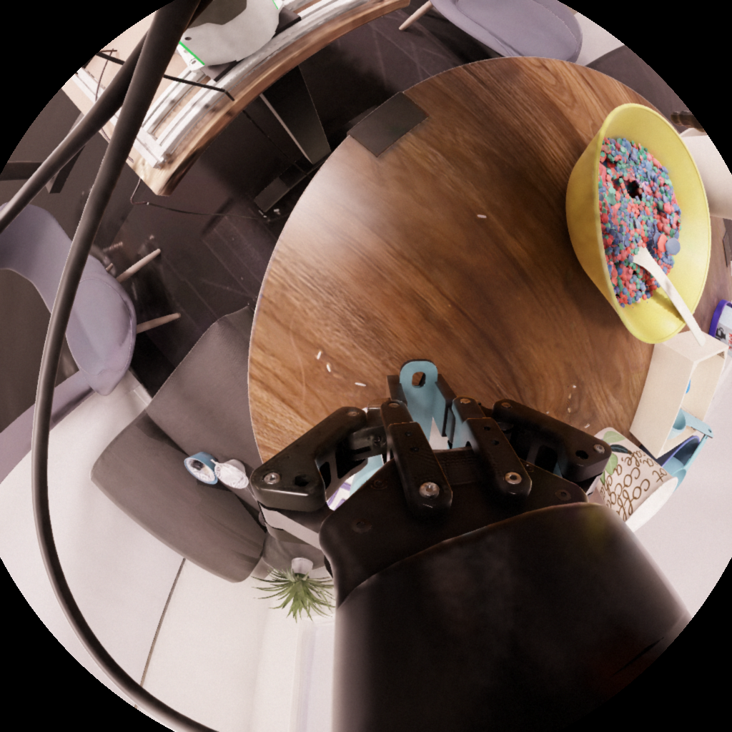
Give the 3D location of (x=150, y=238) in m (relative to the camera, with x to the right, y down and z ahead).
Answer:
(-1.115, -0.660, 1.071)

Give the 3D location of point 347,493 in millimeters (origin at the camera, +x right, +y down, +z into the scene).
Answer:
(-18, 119, 246)

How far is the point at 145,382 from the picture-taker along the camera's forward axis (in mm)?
1422

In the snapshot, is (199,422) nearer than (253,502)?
Yes

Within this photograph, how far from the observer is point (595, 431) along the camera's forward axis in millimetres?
252

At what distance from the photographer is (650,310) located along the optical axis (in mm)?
149

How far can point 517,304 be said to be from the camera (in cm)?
19.1

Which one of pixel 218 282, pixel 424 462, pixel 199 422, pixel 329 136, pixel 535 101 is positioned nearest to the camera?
pixel 424 462

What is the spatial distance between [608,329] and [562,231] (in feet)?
0.359

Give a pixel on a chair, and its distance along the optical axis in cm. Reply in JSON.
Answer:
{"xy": [112, 333], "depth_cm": 81.7}

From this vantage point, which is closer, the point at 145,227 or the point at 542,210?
the point at 542,210

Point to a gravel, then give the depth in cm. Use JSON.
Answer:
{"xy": [621, 170], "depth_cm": 11.4}

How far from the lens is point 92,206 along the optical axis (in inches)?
1.23

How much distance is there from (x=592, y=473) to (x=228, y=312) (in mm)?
1435

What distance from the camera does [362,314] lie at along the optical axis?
0.194 meters

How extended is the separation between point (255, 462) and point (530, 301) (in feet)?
3.949

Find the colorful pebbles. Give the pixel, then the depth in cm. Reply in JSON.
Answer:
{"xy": [627, 214], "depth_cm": 12.9}

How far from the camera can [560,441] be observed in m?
0.090

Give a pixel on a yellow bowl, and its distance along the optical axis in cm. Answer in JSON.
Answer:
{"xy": [582, 189], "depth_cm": 11.3}

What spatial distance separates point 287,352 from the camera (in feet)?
0.673

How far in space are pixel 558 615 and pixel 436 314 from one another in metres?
0.190
